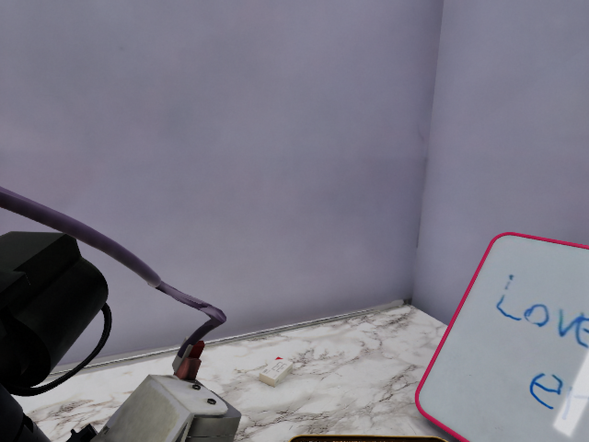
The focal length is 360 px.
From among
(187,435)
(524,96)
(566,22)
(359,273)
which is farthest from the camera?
(359,273)

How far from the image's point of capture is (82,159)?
0.543 m

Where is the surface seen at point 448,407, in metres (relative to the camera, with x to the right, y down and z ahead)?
(0.199, 0.241, 0.463)

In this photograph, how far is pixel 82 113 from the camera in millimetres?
531

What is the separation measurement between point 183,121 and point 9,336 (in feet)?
1.563

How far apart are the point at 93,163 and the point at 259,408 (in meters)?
0.441

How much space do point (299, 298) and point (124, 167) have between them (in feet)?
1.400

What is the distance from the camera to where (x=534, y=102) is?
2.027 ft

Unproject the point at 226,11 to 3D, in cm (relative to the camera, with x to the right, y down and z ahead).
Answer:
(-11.1, -34.3, 58.7)

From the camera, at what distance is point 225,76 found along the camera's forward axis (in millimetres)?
607

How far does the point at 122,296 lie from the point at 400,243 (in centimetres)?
60.2

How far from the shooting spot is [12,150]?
0.504 m

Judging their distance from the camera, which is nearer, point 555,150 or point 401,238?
point 555,150

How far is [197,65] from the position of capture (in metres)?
0.584

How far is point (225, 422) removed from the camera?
218 millimetres

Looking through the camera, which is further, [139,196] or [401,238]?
[401,238]

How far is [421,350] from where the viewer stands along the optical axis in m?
0.667
